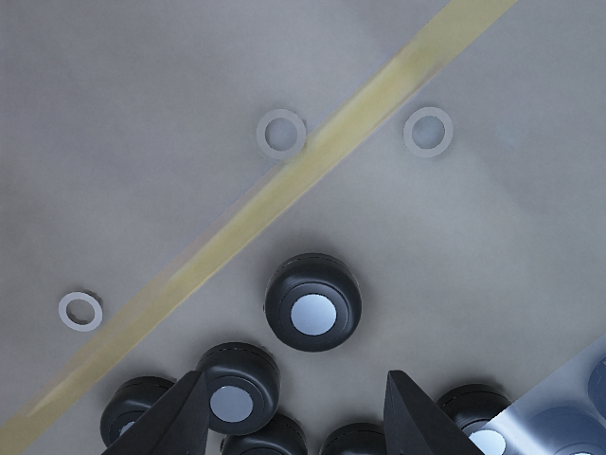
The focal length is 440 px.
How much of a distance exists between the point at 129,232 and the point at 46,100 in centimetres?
4.3

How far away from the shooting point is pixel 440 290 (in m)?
0.14

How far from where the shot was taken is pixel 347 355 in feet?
0.48

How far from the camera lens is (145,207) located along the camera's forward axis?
0.13 m

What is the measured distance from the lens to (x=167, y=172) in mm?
129

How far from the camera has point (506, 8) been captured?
0.378 feet

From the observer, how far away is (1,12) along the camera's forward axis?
11.7 cm

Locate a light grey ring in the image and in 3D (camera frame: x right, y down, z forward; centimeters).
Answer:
(292,153), at (-0.3, -2.1, 12.5)

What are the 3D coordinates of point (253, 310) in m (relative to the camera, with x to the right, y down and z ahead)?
(-0.016, 0.027, 0.142)

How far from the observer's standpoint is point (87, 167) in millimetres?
129

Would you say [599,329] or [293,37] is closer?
[293,37]

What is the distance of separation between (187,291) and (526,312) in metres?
0.11

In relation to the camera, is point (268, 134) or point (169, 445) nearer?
point (169, 445)

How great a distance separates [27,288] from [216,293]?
60mm

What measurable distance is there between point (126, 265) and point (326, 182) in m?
0.07

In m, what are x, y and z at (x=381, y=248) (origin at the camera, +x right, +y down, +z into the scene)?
(0.024, 0.007, 0.136)

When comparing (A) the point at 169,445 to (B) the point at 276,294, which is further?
(B) the point at 276,294

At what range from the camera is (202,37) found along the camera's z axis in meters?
0.12
